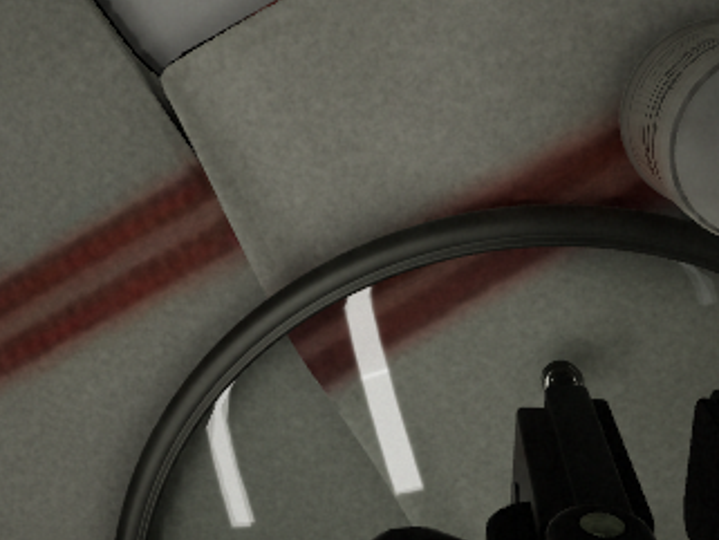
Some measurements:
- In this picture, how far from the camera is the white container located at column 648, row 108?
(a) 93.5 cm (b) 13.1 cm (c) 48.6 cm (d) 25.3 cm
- (d) 25.3 cm
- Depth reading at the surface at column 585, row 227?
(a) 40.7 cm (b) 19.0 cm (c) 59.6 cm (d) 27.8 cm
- (d) 27.8 cm
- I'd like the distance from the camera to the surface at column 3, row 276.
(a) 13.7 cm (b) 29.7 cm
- (b) 29.7 cm
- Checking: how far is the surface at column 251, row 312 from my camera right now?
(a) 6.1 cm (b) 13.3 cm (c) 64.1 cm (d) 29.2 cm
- (d) 29.2 cm
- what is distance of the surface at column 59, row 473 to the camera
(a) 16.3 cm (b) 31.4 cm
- (b) 31.4 cm
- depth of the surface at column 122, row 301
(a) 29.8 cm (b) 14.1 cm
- (a) 29.8 cm
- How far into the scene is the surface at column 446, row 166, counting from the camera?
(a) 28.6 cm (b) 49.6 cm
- (a) 28.6 cm
